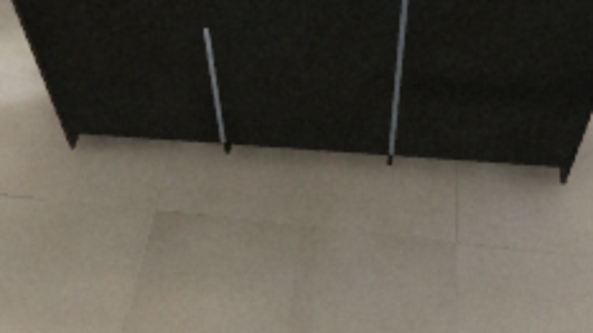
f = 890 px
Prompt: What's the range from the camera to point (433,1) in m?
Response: 1.42 m

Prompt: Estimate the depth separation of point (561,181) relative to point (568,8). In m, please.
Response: 0.40 m

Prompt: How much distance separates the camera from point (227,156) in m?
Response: 1.88 m

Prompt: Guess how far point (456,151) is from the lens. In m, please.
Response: 1.76 m

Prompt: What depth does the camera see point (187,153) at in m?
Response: 1.88 m

